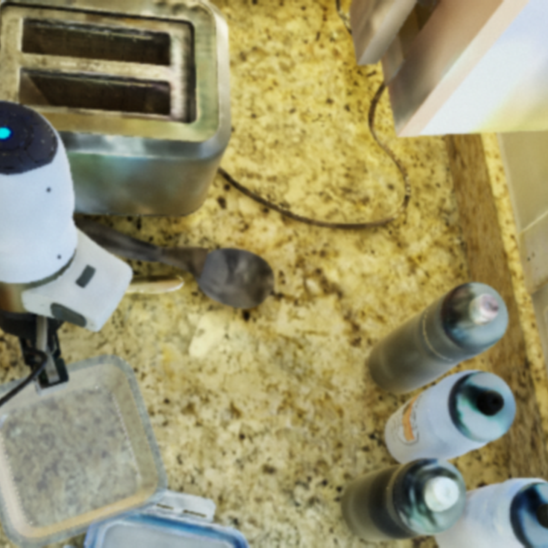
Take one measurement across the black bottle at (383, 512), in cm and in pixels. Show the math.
Real span: about 7.4 cm
Edges: (383, 468), (383, 540)
Span in the image = 540 - 468 = 72 px
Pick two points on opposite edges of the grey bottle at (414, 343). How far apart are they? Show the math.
Real span: about 6.9 cm
Edges: (402, 322), (436, 378)
Span in the image = sqrt((436 - 402)^2 + (378 - 322)^2) = 66 px
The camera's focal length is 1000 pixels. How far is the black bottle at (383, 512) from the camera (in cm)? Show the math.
Depth = focal length * real span / span in the image = 1000 * 7.4 / 72 = 102.8 cm
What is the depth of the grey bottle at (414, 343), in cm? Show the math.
Depth = focal length * real span / span in the image = 1000 * 6.9 / 66 = 104.5 cm
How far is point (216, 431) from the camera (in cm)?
109.6
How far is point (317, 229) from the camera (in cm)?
119.9
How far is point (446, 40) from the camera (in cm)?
62.5
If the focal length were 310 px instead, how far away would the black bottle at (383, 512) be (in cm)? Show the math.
Depth = focal length * real span / span in the image = 310 * 7.4 / 72 = 31.9 cm
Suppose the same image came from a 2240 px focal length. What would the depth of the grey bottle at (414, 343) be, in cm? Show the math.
Depth = focal length * real span / span in the image = 2240 * 6.9 / 66 = 234.2 cm
